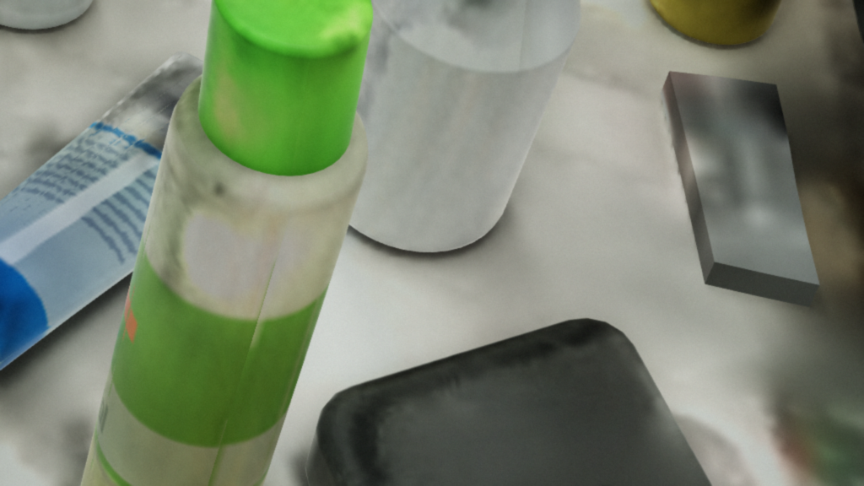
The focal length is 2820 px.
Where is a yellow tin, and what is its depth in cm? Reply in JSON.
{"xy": [674, 16], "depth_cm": 58.8}
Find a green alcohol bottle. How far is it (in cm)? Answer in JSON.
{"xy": [197, 348], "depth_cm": 42.6}
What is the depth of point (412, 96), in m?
0.502
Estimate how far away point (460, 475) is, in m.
0.481
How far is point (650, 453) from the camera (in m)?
0.489
